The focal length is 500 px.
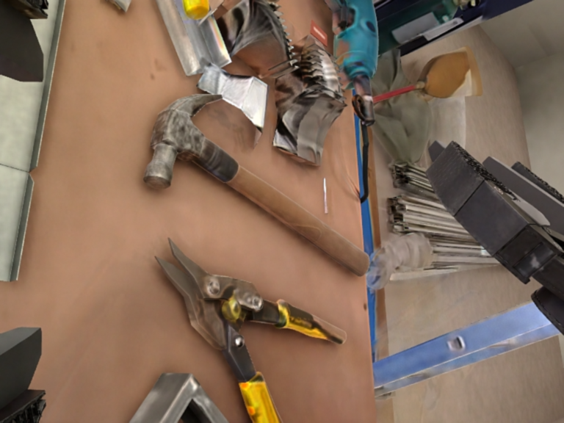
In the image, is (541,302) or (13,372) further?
(541,302)

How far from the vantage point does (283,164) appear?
1.763 ft

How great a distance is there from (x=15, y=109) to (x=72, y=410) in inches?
7.81

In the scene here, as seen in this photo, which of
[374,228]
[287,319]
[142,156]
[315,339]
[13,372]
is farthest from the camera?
[374,228]

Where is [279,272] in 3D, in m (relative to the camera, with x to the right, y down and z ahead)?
(-0.003, 0.061, 0.498)

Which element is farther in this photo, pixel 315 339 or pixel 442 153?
pixel 315 339

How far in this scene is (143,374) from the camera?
1.195ft

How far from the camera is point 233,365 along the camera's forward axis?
416 millimetres

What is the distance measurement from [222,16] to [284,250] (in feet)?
0.781

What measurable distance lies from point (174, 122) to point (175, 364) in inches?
7.49

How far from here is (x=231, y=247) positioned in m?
0.456

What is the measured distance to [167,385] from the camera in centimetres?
35.8

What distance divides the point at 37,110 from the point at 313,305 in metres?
0.322

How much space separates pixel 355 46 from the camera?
24.38 inches

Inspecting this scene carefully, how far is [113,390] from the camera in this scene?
1.130 ft

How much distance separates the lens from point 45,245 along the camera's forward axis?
12.93 inches

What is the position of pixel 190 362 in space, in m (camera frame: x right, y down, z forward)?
(-0.072, 0.120, 0.397)

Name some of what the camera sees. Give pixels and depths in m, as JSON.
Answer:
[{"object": "yellow handled tin snips", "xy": [221, 308], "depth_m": 0.416}, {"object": "folding metal platform", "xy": [450, 349], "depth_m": 1.251}]
